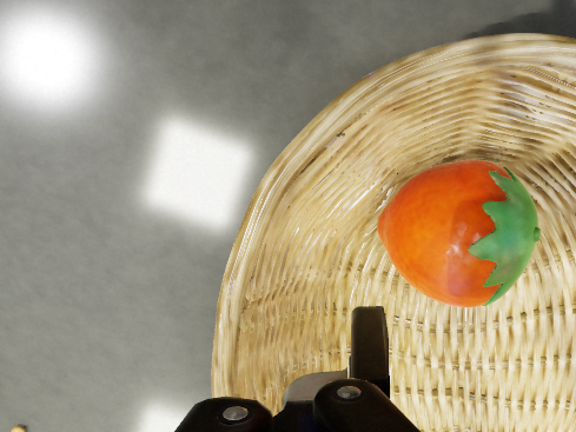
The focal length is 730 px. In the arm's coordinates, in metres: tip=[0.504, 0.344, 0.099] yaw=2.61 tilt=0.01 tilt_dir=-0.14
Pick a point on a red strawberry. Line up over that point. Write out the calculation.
Red strawberry: pixel (474, 205)
Going straight down, the gripper lands at: (477, 268)
Gap right in the picture ≈ -0.001 m
Gap up in the picture ≈ 0.017 m
Picture right, in the arm's axes = (cos(yaw), sin(yaw)) = (cos(2.61), sin(2.61)) = (-0.862, 0.507)
Picture up, in the arm's axes = (-sin(yaw), cos(yaw)) = (-0.507, -0.862)
Move = gap right × picture right + gap up × picture up = -0.001 × (-0.862, 0.507) + 0.017 × (-0.507, -0.862) = (-0.008, -0.015) m
Goal = tip + move = (0.504, 0.344) + (-0.008, -0.015) = (0.496, 0.329) m
Distance to move = √((-0.008)² + (-0.015)²) = 0.017 m
Lined up before moving (within 0.02 m)? 0.017 < 0.02, so yes
